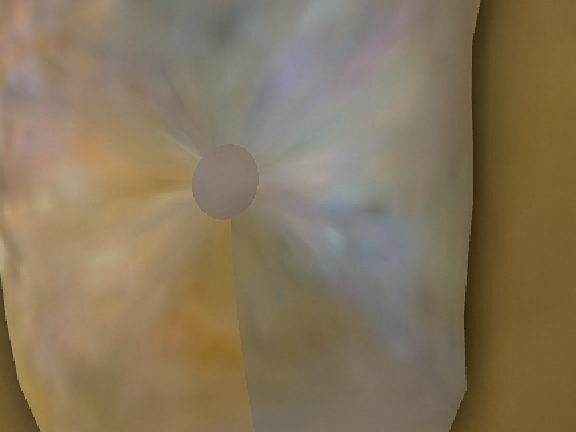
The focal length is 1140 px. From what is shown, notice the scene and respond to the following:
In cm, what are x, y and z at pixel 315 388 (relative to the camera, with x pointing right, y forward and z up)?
(0.2, 10.6, -1.6)

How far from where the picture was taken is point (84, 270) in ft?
0.34

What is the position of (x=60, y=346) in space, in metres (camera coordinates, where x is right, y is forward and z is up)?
(-0.021, 0.105, -0.012)

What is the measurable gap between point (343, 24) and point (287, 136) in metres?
0.01

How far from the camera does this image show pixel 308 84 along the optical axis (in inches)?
3.90

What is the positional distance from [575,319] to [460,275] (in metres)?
0.01

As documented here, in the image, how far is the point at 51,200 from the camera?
100 millimetres

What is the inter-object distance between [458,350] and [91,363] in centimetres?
3.4

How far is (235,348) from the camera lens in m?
0.10

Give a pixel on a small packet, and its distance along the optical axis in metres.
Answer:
(164, 263), 0.103 metres

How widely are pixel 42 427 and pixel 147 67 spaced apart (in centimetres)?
3.7

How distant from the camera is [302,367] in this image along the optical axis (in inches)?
4.14

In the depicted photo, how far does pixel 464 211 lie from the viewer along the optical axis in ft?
0.35

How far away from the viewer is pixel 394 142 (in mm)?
102

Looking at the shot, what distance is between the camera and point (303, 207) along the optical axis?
10.3cm
